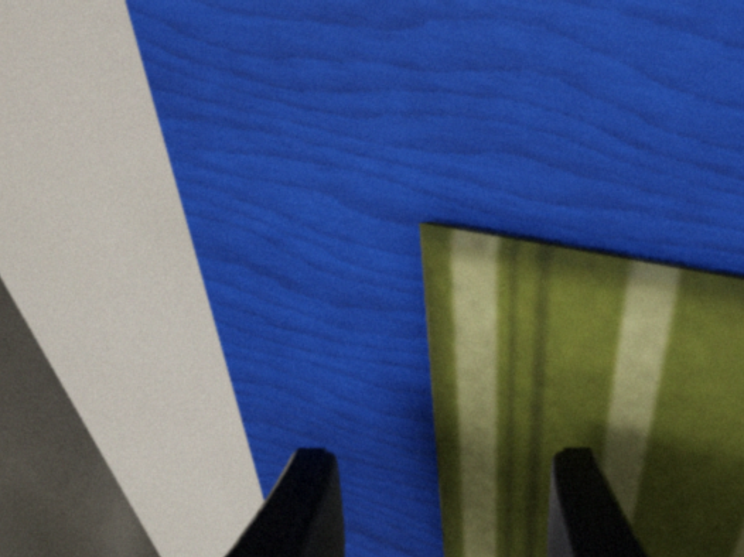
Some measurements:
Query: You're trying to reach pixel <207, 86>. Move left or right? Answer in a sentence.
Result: To reach pixel <207, 86>, the hand has to go left.
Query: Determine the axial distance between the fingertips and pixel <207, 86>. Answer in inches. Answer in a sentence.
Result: In the pointing direction, the distance still to close between the jaws and pixel <207, 86> is 0.8 inches.
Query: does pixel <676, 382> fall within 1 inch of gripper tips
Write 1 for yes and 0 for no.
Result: 0
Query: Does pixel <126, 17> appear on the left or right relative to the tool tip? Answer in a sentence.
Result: Relative to my fingers, pixel <126, 17> is on my left.
